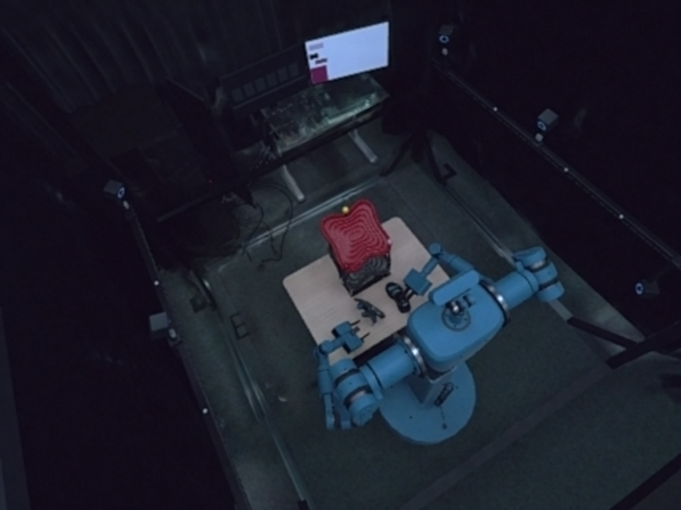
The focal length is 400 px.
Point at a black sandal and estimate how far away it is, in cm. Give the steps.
Location: (403, 308)
Endpoints: (389, 281), (405, 313)
Size in the image = sqrt((405 - 389)^2 + (313 - 281)^2) = 36 px
True size: about 19.3 cm
Distance = focal length * true size / size in the image = 400 * 19.3 / 36 = 214.4 cm
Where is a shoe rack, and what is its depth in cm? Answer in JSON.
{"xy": [361, 256], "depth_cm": 195.3}
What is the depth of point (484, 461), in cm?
226.5
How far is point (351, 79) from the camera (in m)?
2.839
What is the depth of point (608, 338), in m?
2.331
